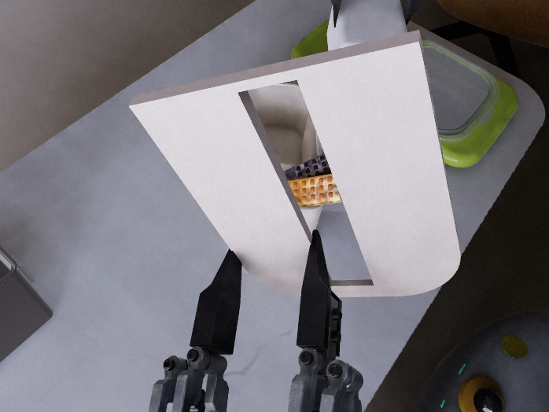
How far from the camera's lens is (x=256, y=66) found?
31.08 inches

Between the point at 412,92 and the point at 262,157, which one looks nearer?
the point at 412,92

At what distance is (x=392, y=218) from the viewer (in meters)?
0.191

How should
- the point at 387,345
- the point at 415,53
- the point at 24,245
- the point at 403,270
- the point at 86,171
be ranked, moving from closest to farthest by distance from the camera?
1. the point at 415,53
2. the point at 403,270
3. the point at 387,345
4. the point at 24,245
5. the point at 86,171

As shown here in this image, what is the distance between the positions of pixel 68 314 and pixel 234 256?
1.304ft

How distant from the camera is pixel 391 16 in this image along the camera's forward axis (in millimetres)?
563

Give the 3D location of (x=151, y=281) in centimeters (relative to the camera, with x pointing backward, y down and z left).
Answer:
(-57.5, 9.6, 15.7)

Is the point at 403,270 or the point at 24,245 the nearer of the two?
the point at 403,270

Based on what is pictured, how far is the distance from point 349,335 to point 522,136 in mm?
473

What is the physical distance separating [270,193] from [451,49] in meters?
0.798

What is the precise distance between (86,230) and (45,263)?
0.063m

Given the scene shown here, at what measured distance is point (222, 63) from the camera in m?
0.788

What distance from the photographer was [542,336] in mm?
685

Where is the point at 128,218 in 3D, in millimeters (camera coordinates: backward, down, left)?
(-618, 18, 201)

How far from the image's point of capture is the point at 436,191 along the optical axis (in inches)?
6.86

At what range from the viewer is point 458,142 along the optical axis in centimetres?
69.0

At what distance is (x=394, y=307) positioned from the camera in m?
0.578
